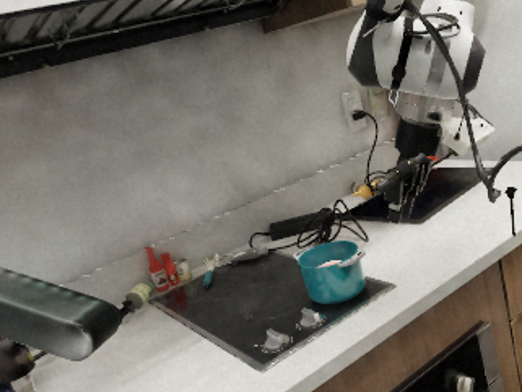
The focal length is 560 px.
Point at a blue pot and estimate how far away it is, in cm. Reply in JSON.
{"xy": [343, 283], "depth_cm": 98.9}
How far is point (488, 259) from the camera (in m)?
1.07
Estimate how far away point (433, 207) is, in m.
1.33
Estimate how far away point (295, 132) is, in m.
1.53
